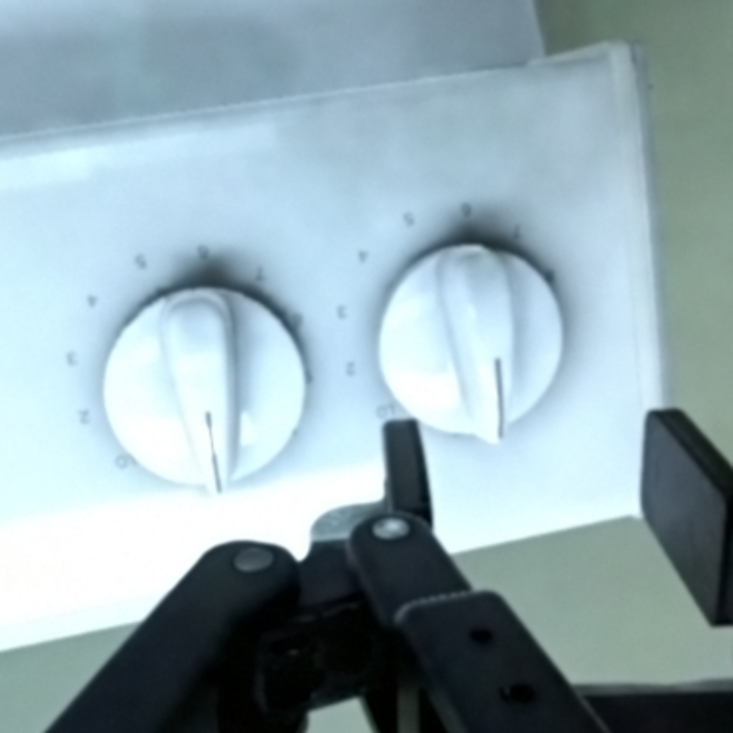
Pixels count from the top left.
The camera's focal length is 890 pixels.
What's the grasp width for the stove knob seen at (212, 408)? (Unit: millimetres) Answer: 52 mm
